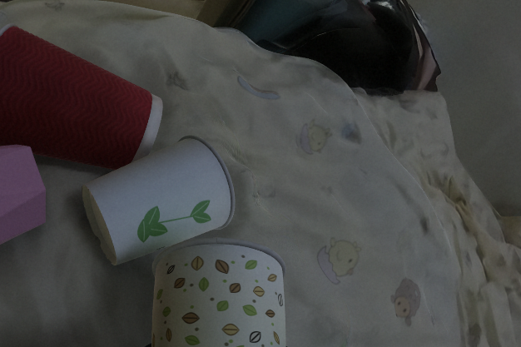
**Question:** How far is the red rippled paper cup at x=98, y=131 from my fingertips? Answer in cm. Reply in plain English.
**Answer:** It measures 14.5 cm.

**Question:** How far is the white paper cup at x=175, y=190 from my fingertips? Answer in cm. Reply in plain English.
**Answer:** It measures 8.9 cm.

